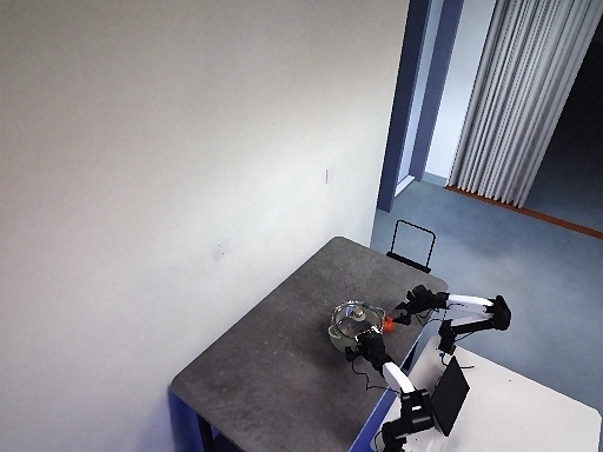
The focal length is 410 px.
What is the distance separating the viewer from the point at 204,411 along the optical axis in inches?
65.24

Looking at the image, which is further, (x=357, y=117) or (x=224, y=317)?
(x=357, y=117)

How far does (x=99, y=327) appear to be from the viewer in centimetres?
133.9

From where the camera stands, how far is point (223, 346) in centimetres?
191.8

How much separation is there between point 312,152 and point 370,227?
1.303 m

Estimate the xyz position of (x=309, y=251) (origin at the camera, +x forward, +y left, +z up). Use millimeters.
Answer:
(2439, -46, -151)

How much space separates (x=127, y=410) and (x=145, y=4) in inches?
56.70

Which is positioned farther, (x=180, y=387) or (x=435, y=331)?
(x=435, y=331)

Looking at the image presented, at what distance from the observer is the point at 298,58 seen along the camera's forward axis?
1.680m

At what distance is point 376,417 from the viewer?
2.447 metres

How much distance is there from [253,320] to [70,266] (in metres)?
1.043

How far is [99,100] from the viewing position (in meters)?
1.063

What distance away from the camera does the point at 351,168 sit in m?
2.506

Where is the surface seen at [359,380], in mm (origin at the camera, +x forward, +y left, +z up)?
(1793, -256, -680)

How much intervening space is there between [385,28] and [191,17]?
1354mm

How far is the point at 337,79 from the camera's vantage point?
6.529 feet

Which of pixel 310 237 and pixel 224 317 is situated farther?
pixel 310 237
